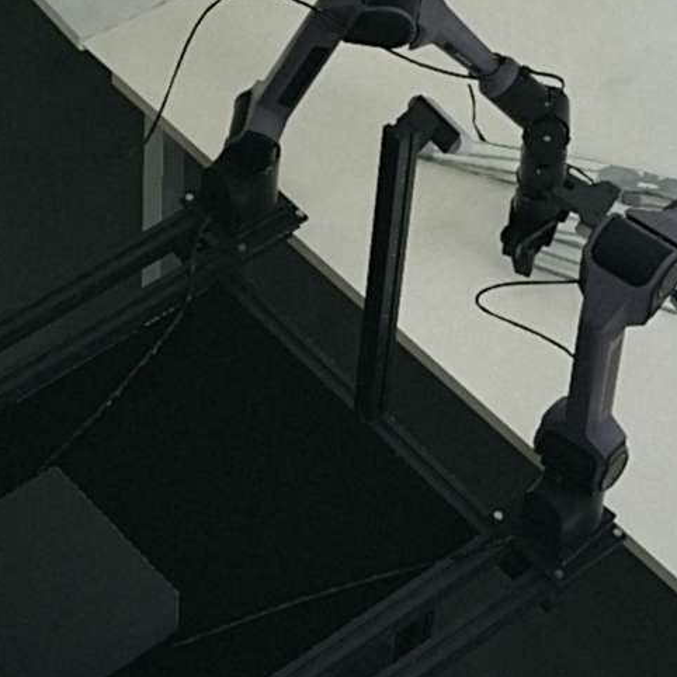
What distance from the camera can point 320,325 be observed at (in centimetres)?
468.9

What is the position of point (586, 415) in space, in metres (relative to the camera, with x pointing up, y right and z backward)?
(-0.084, 0.271, -3.297)

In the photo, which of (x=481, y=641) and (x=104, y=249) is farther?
(x=104, y=249)

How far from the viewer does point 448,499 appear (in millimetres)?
3566

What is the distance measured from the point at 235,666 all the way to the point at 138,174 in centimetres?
161.8

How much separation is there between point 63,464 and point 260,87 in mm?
513

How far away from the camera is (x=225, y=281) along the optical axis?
376.0 cm

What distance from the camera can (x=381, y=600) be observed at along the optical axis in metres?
3.46

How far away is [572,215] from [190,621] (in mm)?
782

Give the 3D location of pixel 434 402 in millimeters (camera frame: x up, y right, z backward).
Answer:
(-98, 147, -4605)

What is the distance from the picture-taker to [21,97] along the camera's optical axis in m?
4.96

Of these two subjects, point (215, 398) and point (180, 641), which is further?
point (215, 398)

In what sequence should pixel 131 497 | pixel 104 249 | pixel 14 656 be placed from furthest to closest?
pixel 104 249, pixel 131 497, pixel 14 656

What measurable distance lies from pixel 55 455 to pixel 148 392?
0.487 feet

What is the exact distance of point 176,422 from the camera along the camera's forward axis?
11.834 ft

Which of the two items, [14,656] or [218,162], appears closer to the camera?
[14,656]

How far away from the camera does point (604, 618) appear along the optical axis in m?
4.37

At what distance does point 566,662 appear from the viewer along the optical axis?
14.165 ft

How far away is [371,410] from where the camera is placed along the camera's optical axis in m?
3.61

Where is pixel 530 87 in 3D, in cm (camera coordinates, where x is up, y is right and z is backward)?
(29.6, 22.7, -355.9)

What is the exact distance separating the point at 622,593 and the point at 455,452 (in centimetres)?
34.3

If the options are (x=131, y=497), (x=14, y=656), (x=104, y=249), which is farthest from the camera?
(x=104, y=249)

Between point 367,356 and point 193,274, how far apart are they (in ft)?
0.94
